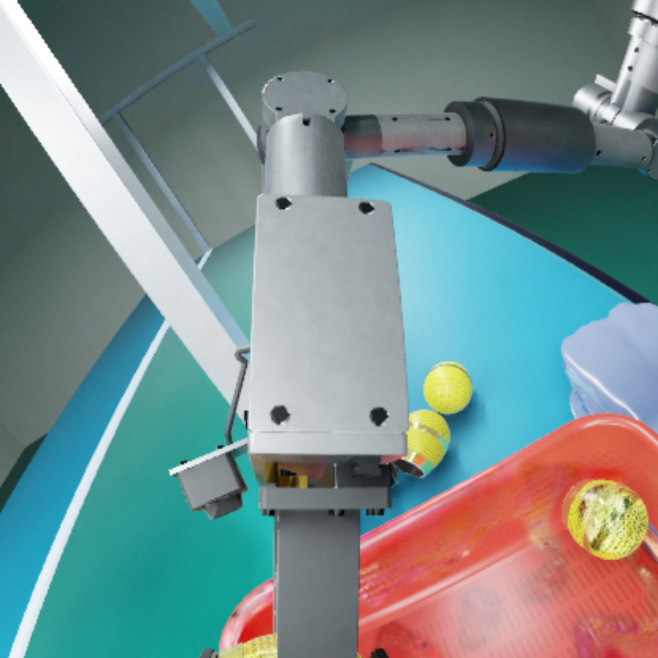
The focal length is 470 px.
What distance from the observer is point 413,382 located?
58.7 centimetres

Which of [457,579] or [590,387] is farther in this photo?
[590,387]

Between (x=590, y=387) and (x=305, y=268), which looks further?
(x=590, y=387)

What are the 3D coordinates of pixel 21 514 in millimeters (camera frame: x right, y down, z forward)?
(-723, 413, 860)

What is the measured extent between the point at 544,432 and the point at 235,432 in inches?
18.13

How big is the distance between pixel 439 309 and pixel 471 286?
0.235 ft

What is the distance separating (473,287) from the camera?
0.720m

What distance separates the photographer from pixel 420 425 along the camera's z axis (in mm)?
431

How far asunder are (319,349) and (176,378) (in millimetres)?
980

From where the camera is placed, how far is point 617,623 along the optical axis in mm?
227

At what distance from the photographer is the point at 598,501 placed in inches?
10.45

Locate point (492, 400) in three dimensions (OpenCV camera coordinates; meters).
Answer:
(0.181, 0.074, 0.489)

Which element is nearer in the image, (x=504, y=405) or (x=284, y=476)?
(x=284, y=476)

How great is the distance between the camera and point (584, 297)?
55.9 cm

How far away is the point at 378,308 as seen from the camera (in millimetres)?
136

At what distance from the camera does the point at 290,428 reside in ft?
0.390

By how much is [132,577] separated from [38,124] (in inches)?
21.09
